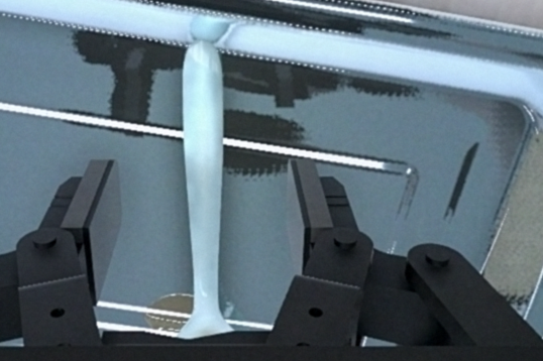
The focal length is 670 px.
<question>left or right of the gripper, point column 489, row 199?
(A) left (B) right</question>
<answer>(B)</answer>
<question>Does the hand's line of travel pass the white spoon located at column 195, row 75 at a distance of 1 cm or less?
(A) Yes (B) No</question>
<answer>(B)</answer>
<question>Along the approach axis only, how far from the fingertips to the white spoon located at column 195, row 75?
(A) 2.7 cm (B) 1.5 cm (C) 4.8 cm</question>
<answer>(A)</answer>
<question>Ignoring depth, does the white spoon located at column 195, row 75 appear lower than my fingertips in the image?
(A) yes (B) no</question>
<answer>(B)</answer>
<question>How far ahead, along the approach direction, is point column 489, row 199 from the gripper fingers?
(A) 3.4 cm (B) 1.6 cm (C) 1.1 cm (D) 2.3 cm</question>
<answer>(A)</answer>
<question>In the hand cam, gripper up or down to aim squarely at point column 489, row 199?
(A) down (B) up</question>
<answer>(A)</answer>
